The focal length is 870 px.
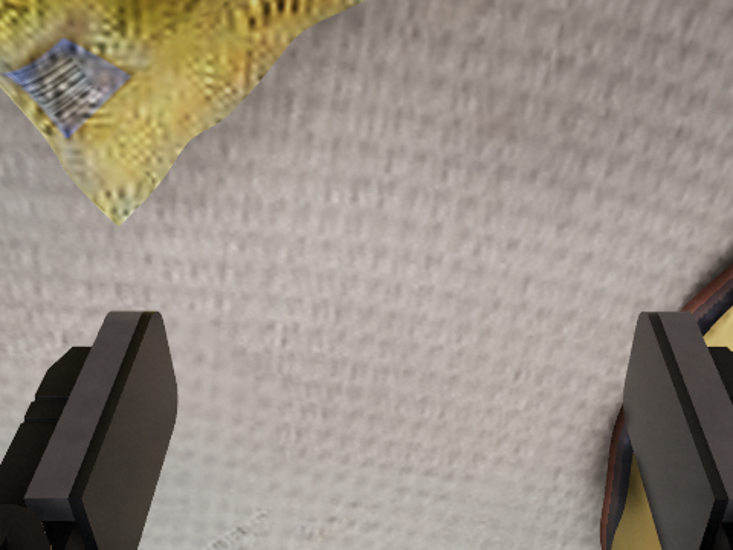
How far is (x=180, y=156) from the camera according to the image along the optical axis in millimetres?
241

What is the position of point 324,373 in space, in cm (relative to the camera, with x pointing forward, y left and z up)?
(28.6, 1.4, -3.2)

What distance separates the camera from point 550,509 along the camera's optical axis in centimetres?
32.1

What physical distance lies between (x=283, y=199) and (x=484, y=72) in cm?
6.7

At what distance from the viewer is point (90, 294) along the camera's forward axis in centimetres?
27.0

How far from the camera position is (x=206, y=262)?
261 mm

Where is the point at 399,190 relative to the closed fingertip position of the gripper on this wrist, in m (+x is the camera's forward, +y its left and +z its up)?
(0.108, -0.004, 0.035)

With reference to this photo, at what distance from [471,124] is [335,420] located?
0.118m

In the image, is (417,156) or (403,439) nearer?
(417,156)

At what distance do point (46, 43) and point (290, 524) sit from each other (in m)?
0.209

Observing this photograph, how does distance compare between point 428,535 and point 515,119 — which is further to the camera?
point 428,535

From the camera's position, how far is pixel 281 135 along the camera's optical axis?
236mm

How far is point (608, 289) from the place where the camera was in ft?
0.860

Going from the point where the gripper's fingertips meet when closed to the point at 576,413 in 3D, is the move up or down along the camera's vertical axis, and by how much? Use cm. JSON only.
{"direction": "down", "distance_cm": 3.5}

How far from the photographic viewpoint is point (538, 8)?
0.700 ft

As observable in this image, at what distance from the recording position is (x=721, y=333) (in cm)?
26.0

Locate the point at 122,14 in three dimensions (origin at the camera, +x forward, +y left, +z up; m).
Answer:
(0.178, 0.049, 0.052)

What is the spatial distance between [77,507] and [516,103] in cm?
16.2

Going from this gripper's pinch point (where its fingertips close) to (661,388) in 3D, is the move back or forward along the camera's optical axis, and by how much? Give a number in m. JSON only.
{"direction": "back", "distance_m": 0.019}

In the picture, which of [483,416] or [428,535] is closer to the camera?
[483,416]

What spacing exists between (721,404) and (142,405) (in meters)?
0.078

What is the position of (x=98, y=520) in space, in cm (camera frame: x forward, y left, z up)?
(10.6, 3.2, -2.9)

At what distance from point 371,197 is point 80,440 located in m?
0.149

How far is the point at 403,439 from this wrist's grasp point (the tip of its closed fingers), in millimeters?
172

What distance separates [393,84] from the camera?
22.6 cm

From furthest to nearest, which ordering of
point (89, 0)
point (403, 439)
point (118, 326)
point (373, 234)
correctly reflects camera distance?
point (403, 439) > point (373, 234) > point (89, 0) > point (118, 326)

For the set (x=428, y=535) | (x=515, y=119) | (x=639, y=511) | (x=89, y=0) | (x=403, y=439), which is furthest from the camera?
(x=428, y=535)
